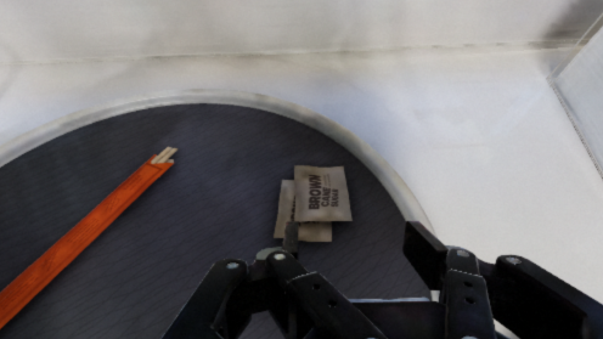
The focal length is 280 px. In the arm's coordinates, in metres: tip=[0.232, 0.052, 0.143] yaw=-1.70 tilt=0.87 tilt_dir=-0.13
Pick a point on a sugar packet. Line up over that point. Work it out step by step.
Sugar packet: pixel (325, 192)
Going straight down, the gripper lands at: (336, 267)
Offset right in the picture ≈ -0.007 m
Offset up in the picture ≈ 0.067 m
Picture right, in the arm's axes = (cos(yaw), sin(yaw)) = (cos(-1.70), sin(-1.70)) = (-0.129, -0.992)
Picture up, in the arm's axes = (-sin(yaw), cos(yaw)) = (0.992, -0.129)
Move = offset right * picture right + offset up * picture up = -0.007 * (-0.129, -0.992) + 0.067 * (0.992, -0.129) = (0.067, -0.002) m
Target = tip + move = (0.232, 0.052) + (0.067, -0.002) = (0.299, 0.050) m
Distance to move = sqrt(0.067^2 + (-0.002)^2) = 0.067 m
Lined up before the move (within 0.02 m)? 0.067 >= 0.02, so no
